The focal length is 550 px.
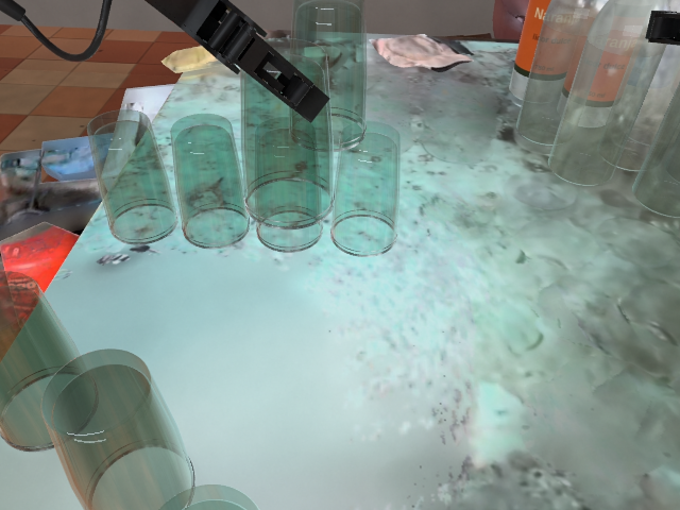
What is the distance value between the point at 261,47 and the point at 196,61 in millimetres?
566

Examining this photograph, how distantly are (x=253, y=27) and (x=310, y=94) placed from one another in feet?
0.194

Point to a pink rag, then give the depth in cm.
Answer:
(439,61), 83.5 cm

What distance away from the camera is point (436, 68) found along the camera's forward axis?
822 millimetres

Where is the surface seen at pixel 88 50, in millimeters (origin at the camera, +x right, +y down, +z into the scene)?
(-108, -90, 238)

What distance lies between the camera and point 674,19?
0.362m

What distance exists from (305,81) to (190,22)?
0.209 feet

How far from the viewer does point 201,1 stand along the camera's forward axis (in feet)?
0.883

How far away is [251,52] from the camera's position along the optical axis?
0.275 m

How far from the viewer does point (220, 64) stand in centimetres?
79.9

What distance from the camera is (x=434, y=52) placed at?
88.6 centimetres

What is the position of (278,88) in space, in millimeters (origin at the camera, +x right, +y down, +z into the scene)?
(-33, -91, 296)

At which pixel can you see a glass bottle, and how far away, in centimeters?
(616, 91), 53.8 centimeters

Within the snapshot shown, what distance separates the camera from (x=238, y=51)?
0.272m

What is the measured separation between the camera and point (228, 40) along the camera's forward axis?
0.278 meters

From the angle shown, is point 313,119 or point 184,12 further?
point 313,119

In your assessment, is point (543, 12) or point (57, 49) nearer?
point (57, 49)

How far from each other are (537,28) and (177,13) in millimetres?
572

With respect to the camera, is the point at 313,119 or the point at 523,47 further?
the point at 523,47
